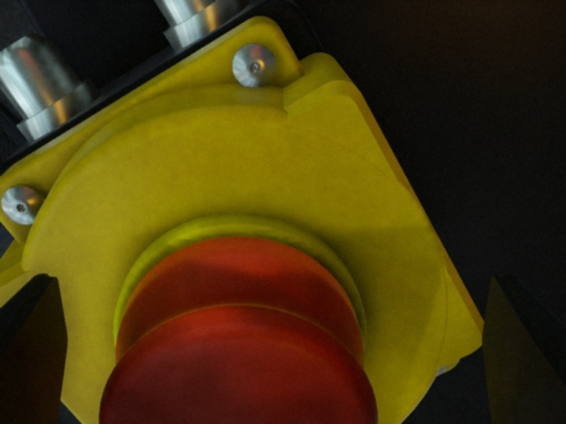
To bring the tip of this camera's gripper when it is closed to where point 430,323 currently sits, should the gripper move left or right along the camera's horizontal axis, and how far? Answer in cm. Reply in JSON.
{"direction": "right", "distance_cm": 2.6}

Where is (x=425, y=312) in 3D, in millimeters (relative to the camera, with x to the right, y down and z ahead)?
(24, 17, 108)

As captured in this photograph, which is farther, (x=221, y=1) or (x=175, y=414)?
(x=221, y=1)

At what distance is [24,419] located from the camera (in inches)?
3.04

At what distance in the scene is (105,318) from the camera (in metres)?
0.11

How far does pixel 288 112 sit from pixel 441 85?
72 mm

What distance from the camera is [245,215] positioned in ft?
0.32

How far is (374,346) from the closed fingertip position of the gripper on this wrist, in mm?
28

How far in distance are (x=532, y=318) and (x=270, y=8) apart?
6.9 centimetres

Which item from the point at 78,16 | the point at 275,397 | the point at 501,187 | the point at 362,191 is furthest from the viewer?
the point at 501,187

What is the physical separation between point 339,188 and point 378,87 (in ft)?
0.21

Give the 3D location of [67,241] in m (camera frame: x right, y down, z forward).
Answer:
(-0.034, 0.005, 0.101)

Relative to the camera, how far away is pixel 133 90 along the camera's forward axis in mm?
115

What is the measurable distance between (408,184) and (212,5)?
0.05m

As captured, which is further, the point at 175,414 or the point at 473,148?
the point at 473,148

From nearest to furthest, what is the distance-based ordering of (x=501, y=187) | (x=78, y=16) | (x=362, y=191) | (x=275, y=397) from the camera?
(x=275, y=397)
(x=362, y=191)
(x=78, y=16)
(x=501, y=187)

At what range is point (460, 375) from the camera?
0.618 feet

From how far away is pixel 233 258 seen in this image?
0.09 meters

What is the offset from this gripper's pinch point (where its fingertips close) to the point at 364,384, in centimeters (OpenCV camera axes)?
(1.1, 0.8, -1.1)

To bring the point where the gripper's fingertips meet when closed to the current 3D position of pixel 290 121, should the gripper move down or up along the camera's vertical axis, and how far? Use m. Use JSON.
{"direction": "up", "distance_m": 0.027}

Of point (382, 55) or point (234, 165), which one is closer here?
point (234, 165)

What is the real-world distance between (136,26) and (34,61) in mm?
31

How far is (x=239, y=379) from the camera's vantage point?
7.6cm

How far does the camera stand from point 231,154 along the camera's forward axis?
0.10 meters

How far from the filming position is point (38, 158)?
10.9 cm

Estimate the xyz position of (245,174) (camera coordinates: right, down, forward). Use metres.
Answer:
(-0.006, -0.006, 0.098)

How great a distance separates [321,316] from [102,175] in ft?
0.13
